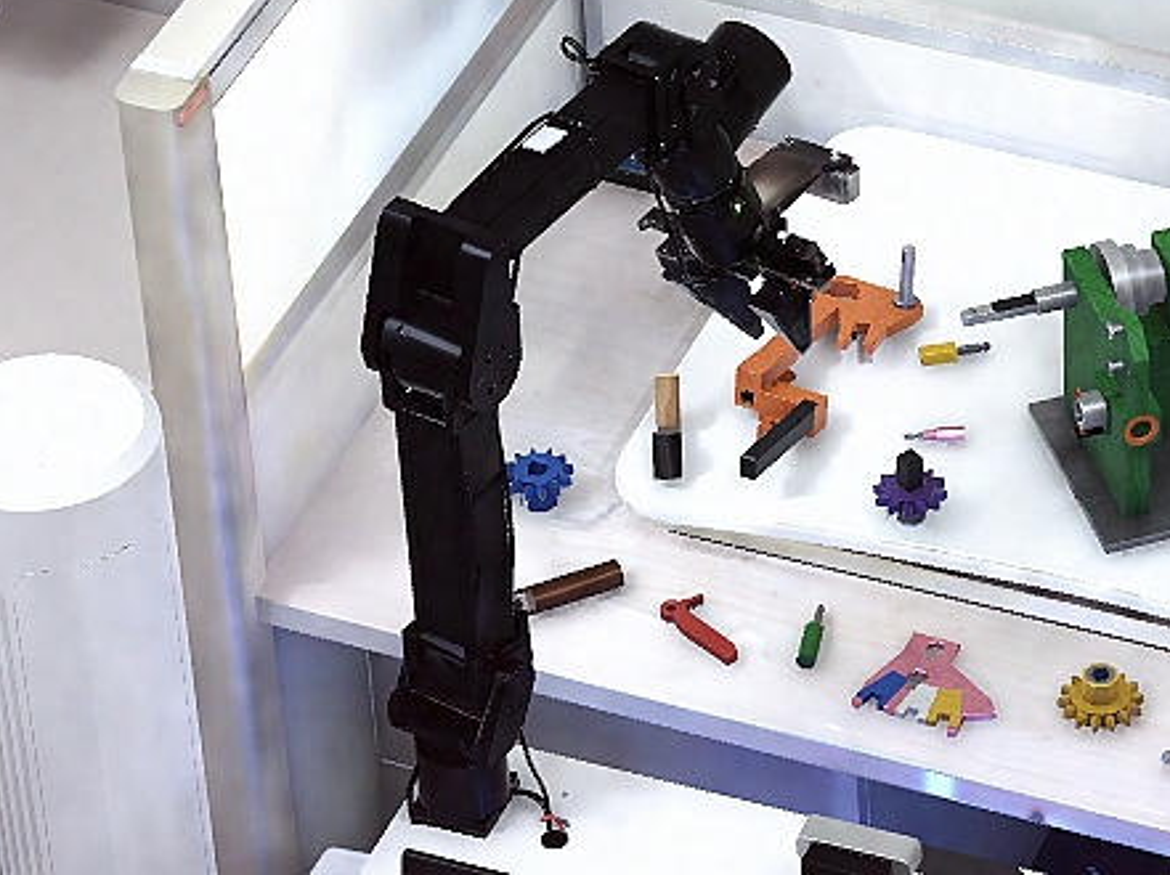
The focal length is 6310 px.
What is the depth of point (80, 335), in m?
4.597
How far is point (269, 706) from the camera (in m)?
4.434
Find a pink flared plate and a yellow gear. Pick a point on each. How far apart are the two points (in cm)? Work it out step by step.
Pink flared plate: at (959, 706), depth ≈ 424.4 cm
Yellow gear: at (1107, 696), depth ≈ 422.5 cm
Offset in the image plane ≈ 9.9 cm
Depth offset = 424.4 - 422.5 = 1.9 cm
Distance = √(offset in the image plane² + depth offset²) = √(9.9² + 1.9²) = 10.1 cm
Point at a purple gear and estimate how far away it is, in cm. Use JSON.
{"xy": [924, 494], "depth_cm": 429.3}
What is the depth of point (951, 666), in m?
4.275
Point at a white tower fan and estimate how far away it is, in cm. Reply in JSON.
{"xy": [19, 446], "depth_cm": 393.9}
